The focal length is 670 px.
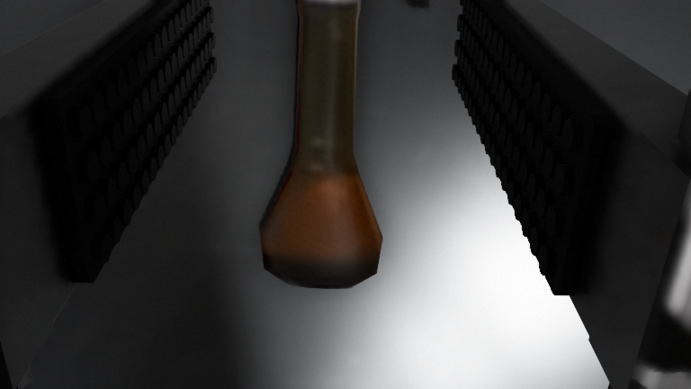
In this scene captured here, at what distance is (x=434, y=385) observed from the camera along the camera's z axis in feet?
0.621

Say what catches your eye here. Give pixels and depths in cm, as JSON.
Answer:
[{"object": "brush", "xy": [339, 239], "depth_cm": 16.9}]

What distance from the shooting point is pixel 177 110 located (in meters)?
0.104

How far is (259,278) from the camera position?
180mm

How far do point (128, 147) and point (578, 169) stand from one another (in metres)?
0.051

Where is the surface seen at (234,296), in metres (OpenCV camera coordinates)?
(-0.030, 0.028, 0.182)

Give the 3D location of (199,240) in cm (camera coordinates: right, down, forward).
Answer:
(-3.9, 1.2, 17.7)

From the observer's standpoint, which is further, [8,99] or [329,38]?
[329,38]

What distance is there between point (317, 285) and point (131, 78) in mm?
107

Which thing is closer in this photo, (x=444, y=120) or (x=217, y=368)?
(x=444, y=120)

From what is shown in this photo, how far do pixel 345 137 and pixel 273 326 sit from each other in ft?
0.191

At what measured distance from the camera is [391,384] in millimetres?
189

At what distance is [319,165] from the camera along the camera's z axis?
0.164 m

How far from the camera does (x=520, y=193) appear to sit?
0.083 meters

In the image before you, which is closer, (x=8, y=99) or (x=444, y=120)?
(x=8, y=99)

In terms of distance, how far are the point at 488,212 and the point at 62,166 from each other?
0.129 meters

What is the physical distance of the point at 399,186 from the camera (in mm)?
172

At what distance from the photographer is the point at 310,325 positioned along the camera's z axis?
7.25 inches
